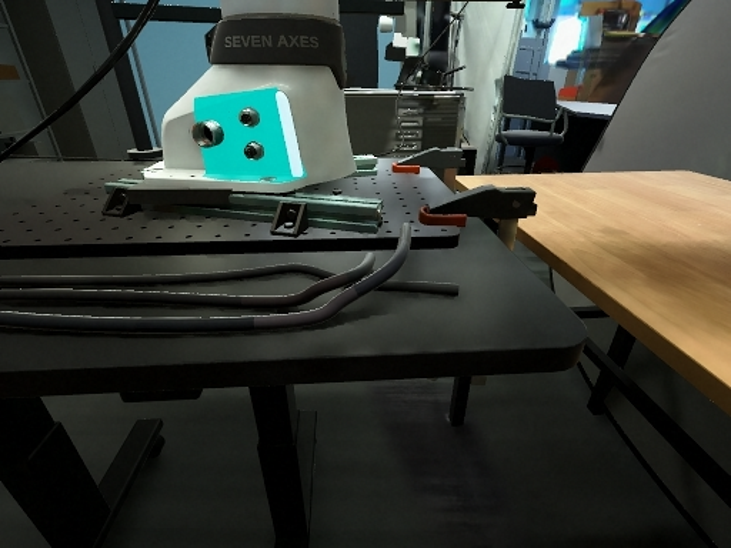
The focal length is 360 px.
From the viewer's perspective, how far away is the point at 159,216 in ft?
1.212

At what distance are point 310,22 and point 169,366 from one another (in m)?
0.299

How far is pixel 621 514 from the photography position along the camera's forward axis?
0.884 m

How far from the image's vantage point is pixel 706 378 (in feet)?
0.916

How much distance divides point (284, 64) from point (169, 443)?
1119 millimetres

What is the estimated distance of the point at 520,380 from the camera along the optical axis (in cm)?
128.1

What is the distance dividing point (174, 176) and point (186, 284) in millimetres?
147

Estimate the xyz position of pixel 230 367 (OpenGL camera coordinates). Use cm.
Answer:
(-7.4, -5.1, -19.8)

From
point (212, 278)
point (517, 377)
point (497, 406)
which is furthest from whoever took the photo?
point (517, 377)

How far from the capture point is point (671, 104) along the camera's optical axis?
1.072 metres

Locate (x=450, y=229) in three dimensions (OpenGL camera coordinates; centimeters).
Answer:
(7.9, 4.2, -33.7)

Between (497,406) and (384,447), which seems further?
(497,406)

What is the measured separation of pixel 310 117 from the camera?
343 mm

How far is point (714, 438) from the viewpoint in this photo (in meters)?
0.816

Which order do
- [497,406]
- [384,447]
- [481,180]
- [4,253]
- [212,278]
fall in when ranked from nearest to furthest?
1. [212,278]
2. [4,253]
3. [481,180]
4. [384,447]
5. [497,406]

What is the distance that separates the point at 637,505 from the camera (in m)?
0.902

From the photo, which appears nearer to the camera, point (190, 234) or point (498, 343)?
point (498, 343)

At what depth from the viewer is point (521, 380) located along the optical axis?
1.281 meters

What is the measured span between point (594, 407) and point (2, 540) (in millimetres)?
1591

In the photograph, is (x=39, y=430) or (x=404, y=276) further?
(x=39, y=430)

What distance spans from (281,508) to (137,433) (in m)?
0.521

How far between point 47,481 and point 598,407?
1.367m

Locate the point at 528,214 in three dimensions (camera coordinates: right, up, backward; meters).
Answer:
(0.154, 0.056, -0.343)
